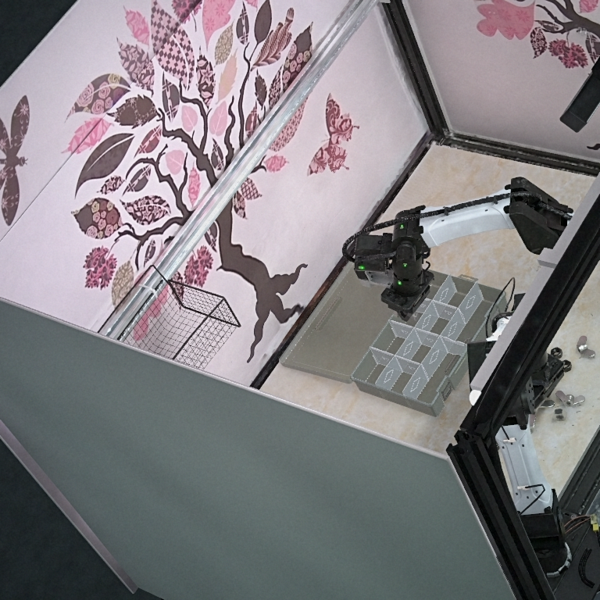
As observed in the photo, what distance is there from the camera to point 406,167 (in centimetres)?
343.2

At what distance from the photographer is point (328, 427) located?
72.19 inches

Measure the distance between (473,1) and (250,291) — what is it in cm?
74.5

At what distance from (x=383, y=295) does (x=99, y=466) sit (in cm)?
71.7

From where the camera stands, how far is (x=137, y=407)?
2.171 metres

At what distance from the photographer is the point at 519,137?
3.384 m

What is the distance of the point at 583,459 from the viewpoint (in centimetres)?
276.8

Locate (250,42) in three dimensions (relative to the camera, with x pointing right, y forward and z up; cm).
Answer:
(-9.5, 293.4, 49.5)

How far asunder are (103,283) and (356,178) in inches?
31.12

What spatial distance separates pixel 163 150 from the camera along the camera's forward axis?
9.221 ft

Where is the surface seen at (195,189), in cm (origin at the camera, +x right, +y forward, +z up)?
(-19.9, 291.8, 21.1)

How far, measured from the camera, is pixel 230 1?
285.6 cm

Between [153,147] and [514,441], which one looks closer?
[514,441]

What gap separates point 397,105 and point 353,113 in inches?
6.33

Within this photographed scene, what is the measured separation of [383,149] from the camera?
3.405m

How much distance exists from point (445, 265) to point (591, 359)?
1.380 ft

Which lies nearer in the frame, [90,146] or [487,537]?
[487,537]

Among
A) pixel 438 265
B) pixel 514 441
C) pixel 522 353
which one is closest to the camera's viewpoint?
pixel 522 353

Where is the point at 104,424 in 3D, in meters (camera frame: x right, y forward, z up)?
(-0.299, 2.331, -0.190)

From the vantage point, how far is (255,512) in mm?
2248

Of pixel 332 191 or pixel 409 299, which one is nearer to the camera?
pixel 409 299

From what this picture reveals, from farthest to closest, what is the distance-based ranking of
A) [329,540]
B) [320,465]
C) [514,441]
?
[514,441] > [329,540] > [320,465]

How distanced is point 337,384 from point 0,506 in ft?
4.972
